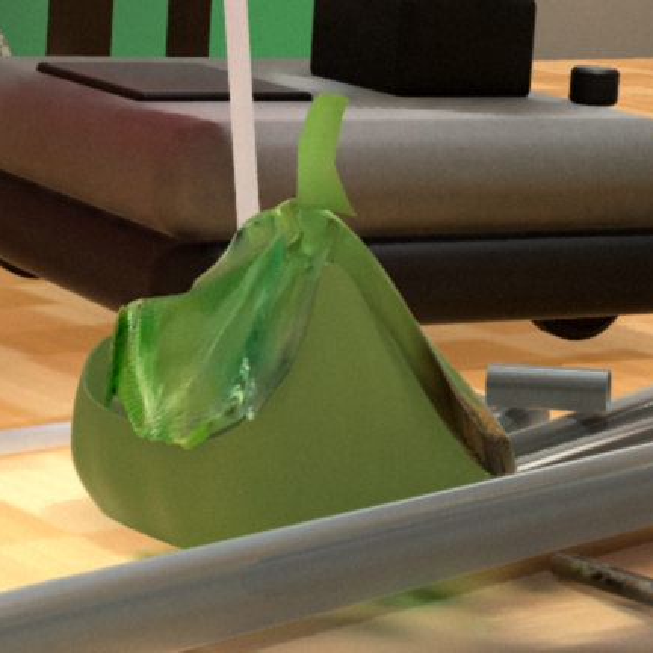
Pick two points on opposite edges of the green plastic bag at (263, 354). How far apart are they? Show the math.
True size ≈ 21.5 cm
Edges: (71, 447), (397, 291)
Size in pixels = √((397 - 71)² + (447 - 291)²) = 361 px
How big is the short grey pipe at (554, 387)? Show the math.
True size ≈ 8.4 cm
Edges: (485, 384), (610, 390)
Size in pixels = √((610 - 485)² + (390 - 384)²) = 125 px
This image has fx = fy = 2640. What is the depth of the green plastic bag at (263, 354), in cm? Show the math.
Distance from the camera = focal length · true size / size in pixels = 2640 · 21.5 / 361 = 157.2 cm
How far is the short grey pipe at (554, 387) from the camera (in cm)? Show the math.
Distance from the camera = focal length · true size / size in pixels = 2640 · 8.4 / 125 = 177.4 cm
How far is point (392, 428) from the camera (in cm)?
147.6
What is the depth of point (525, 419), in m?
1.75
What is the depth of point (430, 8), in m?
2.12
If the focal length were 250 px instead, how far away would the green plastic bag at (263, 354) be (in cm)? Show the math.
Distance from the camera = focal length · true size / size in pixels = 250 · 21.5 / 361 = 14.9 cm
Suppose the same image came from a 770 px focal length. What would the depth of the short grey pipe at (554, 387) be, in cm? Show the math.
Distance from the camera = focal length · true size / size in pixels = 770 · 8.4 / 125 = 51.7 cm
